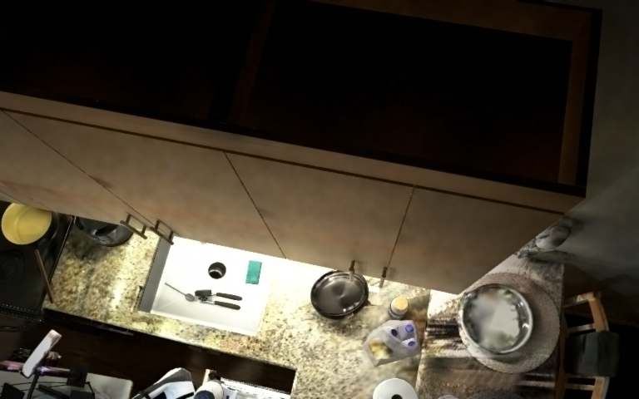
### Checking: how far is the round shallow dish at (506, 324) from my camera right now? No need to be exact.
2.2 metres

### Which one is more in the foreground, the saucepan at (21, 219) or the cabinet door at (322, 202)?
The cabinet door

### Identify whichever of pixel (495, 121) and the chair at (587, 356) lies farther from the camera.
The chair at (587, 356)

